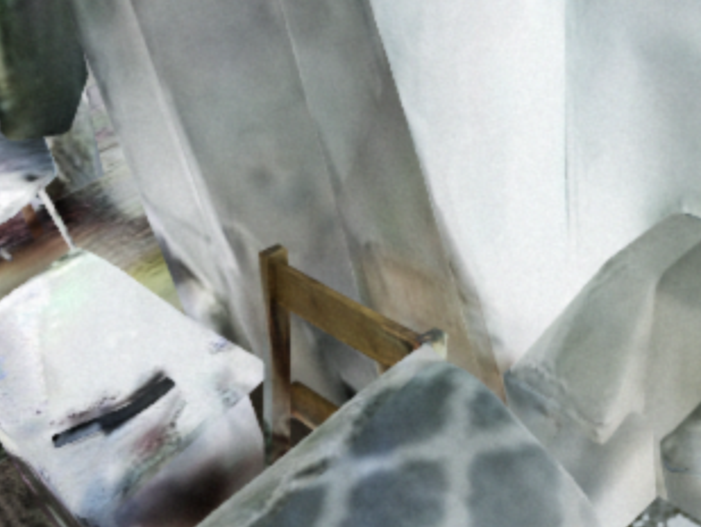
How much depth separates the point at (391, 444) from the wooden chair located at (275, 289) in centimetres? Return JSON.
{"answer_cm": 31.7}
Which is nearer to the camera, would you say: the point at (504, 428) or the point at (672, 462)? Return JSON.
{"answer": "point at (672, 462)"}
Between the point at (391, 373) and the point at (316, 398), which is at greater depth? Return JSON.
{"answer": "point at (316, 398)"}
